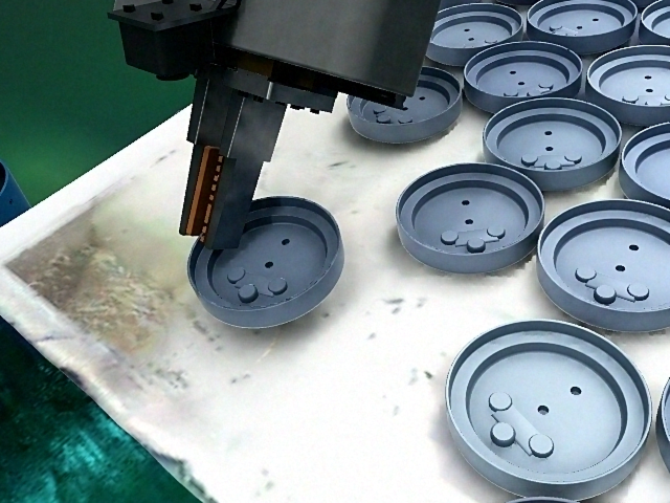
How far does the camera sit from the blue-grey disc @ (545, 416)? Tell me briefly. 220 millimetres from the camera.
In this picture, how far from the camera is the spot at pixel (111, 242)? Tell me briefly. 337 millimetres or so.
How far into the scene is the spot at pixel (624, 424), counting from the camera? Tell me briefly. Close to 212 millimetres.
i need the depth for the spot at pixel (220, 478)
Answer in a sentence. I'd say 228 millimetres.
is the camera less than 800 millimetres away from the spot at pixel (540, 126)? yep
